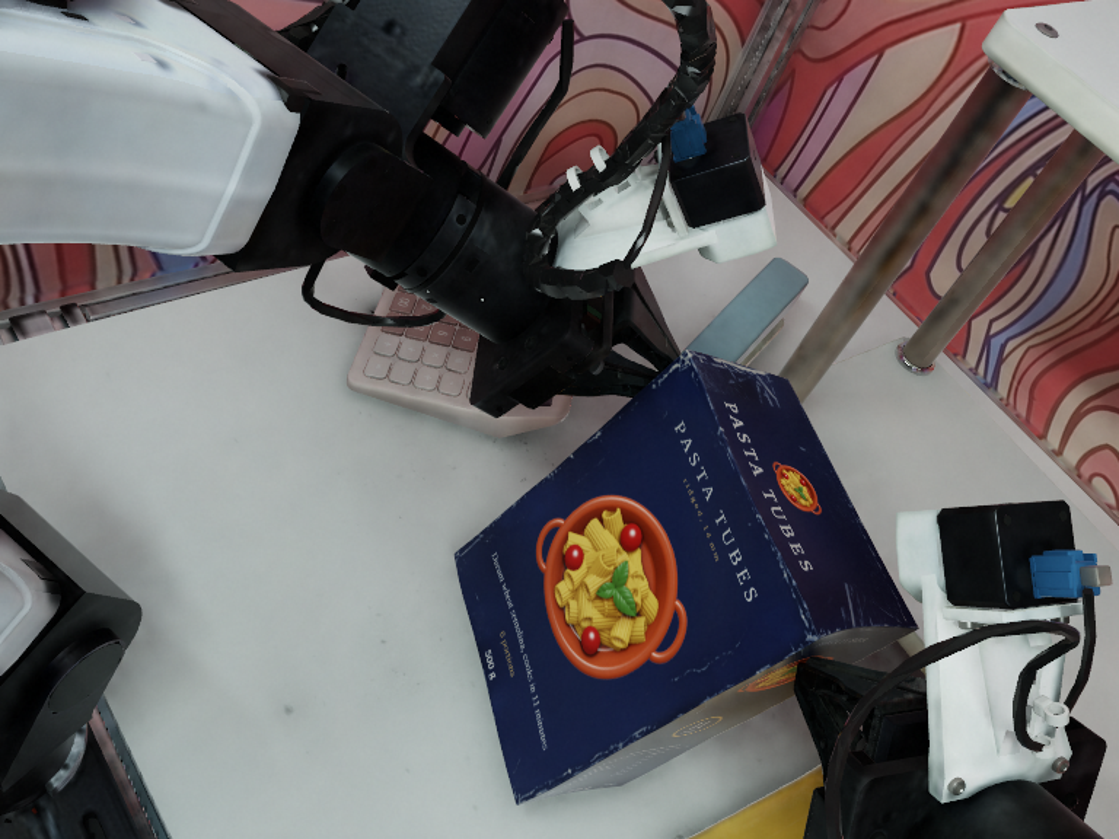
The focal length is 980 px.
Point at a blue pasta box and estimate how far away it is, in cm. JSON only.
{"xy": [622, 619], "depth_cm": 45.2}
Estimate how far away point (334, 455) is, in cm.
60.6
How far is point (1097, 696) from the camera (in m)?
0.579
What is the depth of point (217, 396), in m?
0.607
